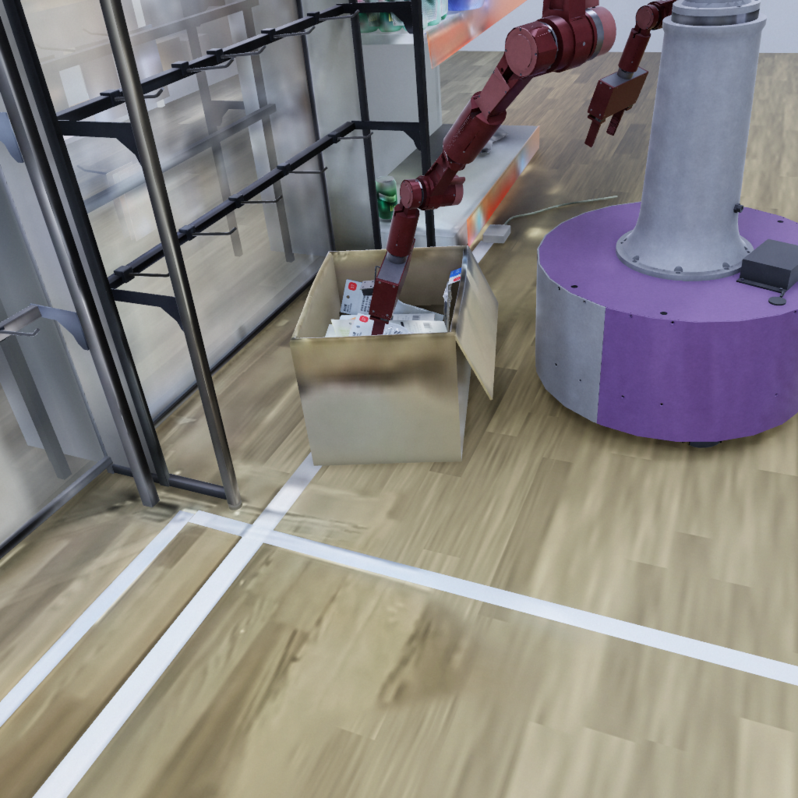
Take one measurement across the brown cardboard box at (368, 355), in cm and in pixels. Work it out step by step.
True span: about 40.2 cm
Endpoints: (292, 358), (495, 352)
Span in the image = sqrt((495 - 292)^2 + (358 - 352)^2) = 203 px
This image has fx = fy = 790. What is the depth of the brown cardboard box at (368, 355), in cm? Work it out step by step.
Depth = focal length * true span / span in the image = 790 * 40.2 / 203 = 156.4 cm
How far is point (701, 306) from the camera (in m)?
1.35
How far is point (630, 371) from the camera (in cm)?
140.5
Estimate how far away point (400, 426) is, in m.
1.49
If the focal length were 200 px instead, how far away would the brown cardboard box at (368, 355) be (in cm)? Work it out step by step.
Depth = focal length * true span / span in the image = 200 * 40.2 / 203 = 39.6 cm
